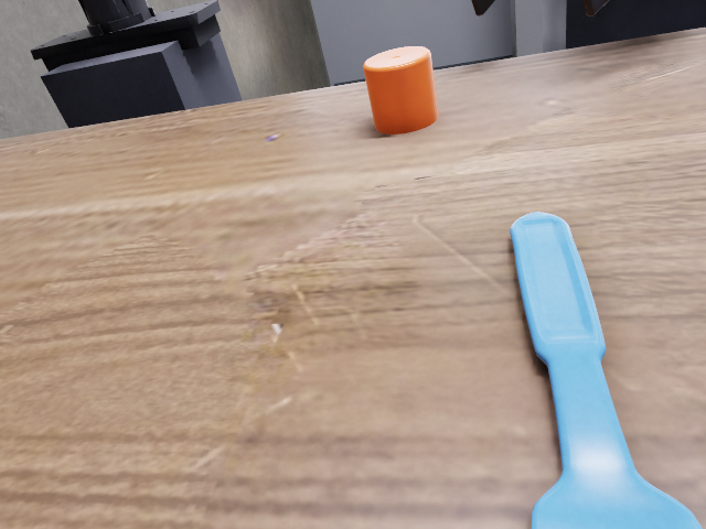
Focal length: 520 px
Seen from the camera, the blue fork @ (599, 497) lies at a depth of 7.8 cm.
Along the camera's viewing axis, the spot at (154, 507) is 9.6 cm out.
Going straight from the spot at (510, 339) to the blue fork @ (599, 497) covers 3.8 cm.
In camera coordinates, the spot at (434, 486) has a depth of 8.8 cm.
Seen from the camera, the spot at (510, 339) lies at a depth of 11.0 cm.
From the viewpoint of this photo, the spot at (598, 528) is 7.5 cm away.
